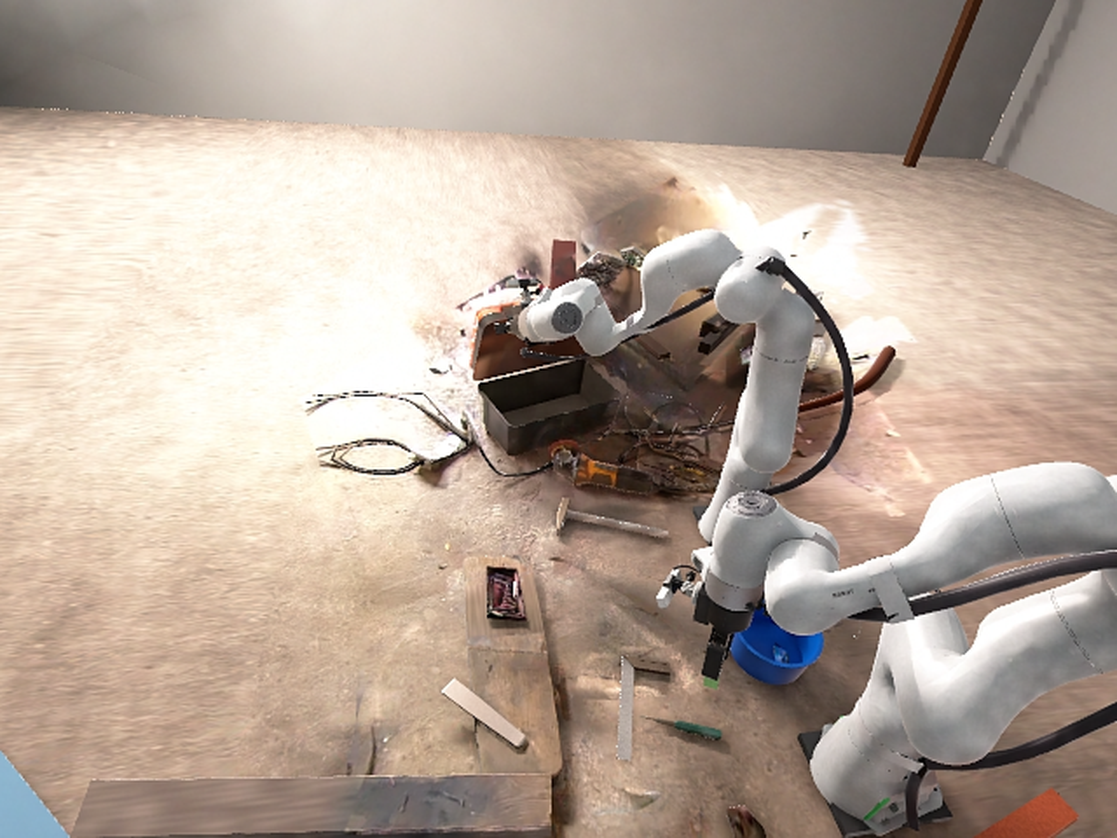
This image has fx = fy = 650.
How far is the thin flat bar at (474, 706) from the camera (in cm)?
118.1
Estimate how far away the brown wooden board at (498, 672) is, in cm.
122.0
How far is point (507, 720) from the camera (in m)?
1.15
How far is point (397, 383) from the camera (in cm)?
203.0
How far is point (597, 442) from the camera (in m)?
1.88
